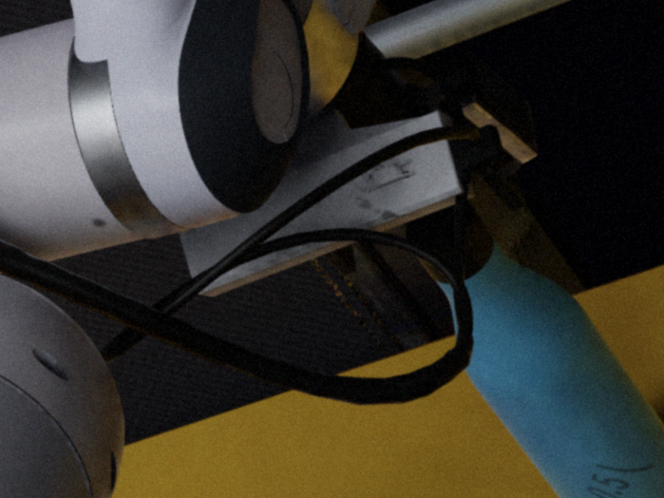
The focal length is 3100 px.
What is the depth value of the light blue bottle at column 578, row 400? Answer in metres. Answer in JSON.
Answer: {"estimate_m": 1.61}
How far away from the viewer does the spot at column 69, row 108 sit? Answer in metres. Answer in JSON.
Answer: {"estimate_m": 1.25}
checking depth order, the spot at column 479, row 342 or the spot at column 182, row 167 nearer the camera? Answer in JSON.
Answer: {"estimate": "spot at column 182, row 167"}
Compare the depth of the spot at column 253, row 446 and the spot at column 510, row 127; which is closer to the camera? Answer in JSON.
Answer: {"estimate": "spot at column 510, row 127"}
How far away does the spot at column 271, row 188 sit from the point where this was shot? Answer in metres. Answer in JSON.
Answer: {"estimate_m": 1.27}
